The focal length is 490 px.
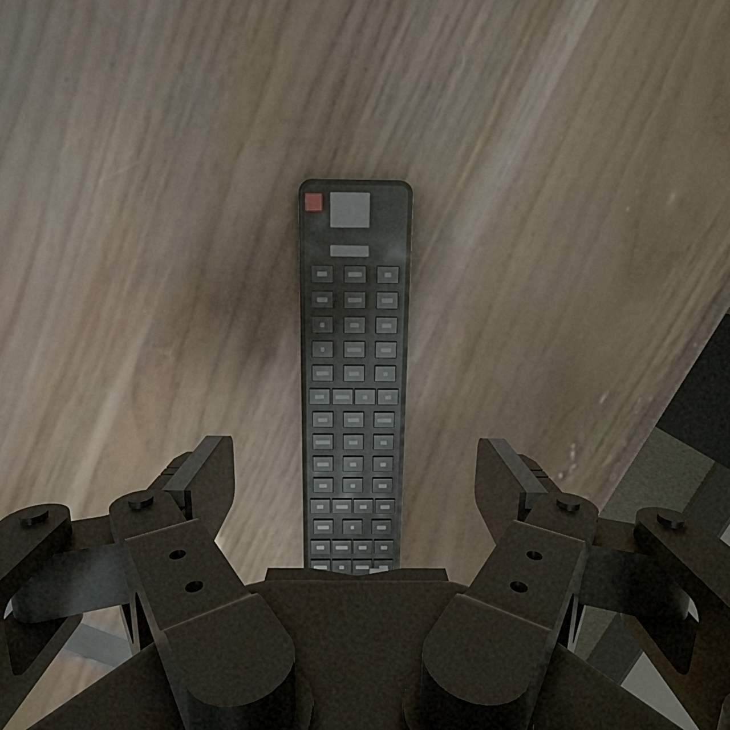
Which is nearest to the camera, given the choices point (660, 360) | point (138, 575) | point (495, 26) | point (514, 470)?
point (138, 575)

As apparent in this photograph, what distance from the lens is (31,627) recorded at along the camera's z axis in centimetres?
9.3

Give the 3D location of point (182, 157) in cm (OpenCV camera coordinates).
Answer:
(-6.9, -7.9, 18.4)

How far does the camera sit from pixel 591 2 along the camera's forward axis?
0.576 feet

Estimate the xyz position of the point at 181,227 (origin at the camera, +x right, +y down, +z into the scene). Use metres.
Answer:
(-0.072, -0.054, 0.190)

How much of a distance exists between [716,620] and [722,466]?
1.358 m

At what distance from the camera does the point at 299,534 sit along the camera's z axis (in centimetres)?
22.1

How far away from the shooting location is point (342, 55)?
0.178 metres

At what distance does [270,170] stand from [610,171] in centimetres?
13.2

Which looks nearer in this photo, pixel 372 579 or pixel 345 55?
pixel 372 579

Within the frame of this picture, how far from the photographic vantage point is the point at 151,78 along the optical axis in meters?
0.178

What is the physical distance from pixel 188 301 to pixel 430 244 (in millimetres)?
100

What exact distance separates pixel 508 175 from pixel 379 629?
0.171m

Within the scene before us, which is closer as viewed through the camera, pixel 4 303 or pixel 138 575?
pixel 138 575

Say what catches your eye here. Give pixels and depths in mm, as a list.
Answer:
- black tv remote [360, 296]: 178 mm

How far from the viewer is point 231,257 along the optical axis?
193 mm

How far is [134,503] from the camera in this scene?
0.099 m

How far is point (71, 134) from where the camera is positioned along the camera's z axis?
0.596 feet
